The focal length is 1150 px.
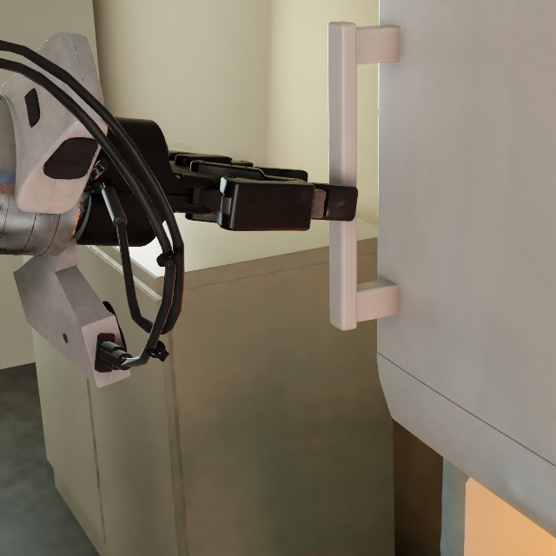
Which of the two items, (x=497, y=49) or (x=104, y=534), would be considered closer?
(x=497, y=49)

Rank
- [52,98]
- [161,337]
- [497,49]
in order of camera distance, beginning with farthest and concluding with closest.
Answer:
[161,337]
[497,49]
[52,98]

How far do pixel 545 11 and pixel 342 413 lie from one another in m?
1.533

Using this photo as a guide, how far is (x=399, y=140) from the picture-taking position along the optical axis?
0.741 m

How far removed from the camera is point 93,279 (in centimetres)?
220.2

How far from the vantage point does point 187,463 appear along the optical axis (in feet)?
6.412

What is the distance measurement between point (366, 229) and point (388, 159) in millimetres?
1277

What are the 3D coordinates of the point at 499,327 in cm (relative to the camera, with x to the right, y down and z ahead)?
(12.8, 2.8, 66.4)

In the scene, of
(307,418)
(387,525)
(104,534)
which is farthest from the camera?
(104,534)

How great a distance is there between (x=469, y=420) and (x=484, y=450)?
21mm

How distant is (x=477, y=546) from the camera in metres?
0.876

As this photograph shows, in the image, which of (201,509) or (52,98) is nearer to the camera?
(52,98)

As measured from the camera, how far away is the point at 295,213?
0.653 meters

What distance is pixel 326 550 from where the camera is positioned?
2135 mm

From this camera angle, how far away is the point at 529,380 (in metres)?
0.644

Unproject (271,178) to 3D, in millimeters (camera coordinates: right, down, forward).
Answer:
(-4, -58, 673)

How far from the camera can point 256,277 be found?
1.920 metres

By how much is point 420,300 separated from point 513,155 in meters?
0.146

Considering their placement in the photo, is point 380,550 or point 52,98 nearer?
point 52,98

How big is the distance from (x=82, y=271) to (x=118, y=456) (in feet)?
1.221

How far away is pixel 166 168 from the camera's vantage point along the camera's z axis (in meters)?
0.642

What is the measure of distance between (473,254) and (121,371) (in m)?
0.219

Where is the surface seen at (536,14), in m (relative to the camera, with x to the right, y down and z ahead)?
(0.133, -0.136, 0.592)
